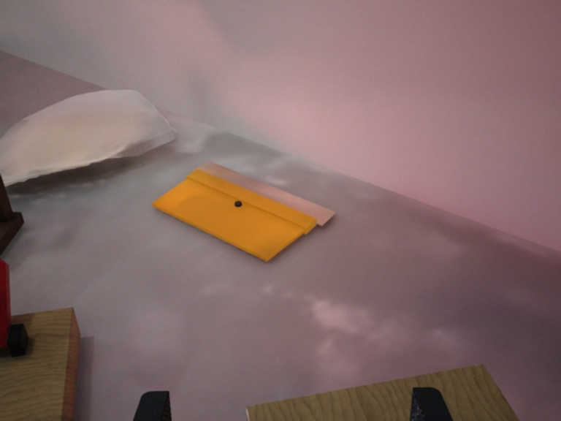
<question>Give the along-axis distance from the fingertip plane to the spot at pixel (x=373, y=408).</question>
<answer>Approx. 10.3cm.</answer>
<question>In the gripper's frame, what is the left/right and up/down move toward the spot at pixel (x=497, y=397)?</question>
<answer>Right 11.4cm / down 8.2cm.</answer>
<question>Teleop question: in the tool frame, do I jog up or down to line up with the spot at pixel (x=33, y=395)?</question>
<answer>Down.</answer>
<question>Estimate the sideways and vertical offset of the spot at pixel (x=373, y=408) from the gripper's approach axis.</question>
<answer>Right 4.7cm / down 8.3cm.</answer>
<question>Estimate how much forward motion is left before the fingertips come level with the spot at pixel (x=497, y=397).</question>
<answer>Approx. 11.0cm.</answer>
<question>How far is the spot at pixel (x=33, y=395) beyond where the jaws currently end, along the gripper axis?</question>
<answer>Approx. 19.9cm.</answer>
